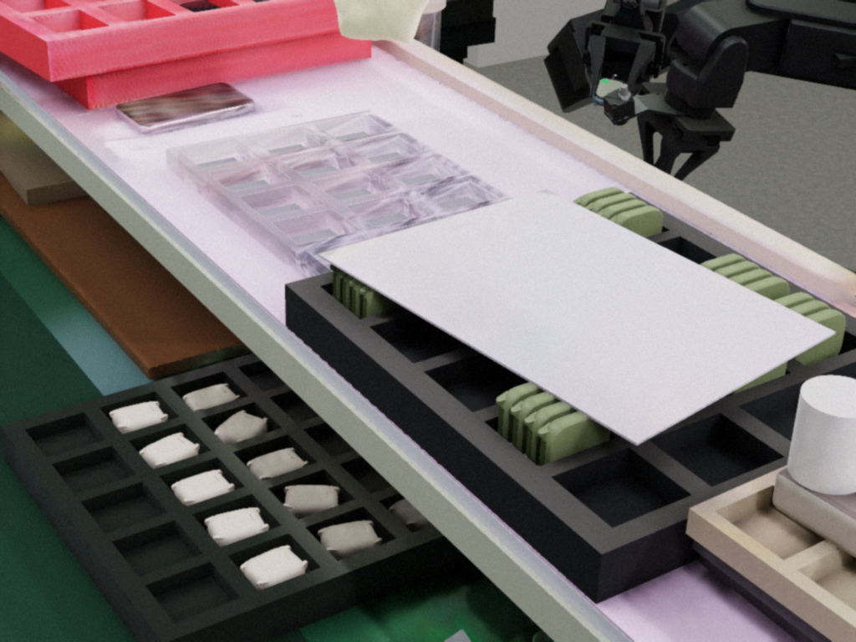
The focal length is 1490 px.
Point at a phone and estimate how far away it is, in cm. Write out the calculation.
Location: (226, 101)
Edges: (124, 121), (245, 95)
Span in pixels = √((245 − 124)² + (121 − 95)²) = 124 px
Actual span ≈ 13.1 cm
Depth = focal length × actual span / span in pixels = 1490 × 13.1 / 124 = 157.4 cm
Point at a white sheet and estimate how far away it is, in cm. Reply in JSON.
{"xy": [538, 280], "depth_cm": 107.1}
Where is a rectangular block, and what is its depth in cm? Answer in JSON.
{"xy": [823, 515], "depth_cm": 81.4}
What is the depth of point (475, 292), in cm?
105.1
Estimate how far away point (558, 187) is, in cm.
136.9
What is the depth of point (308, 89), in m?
1.574
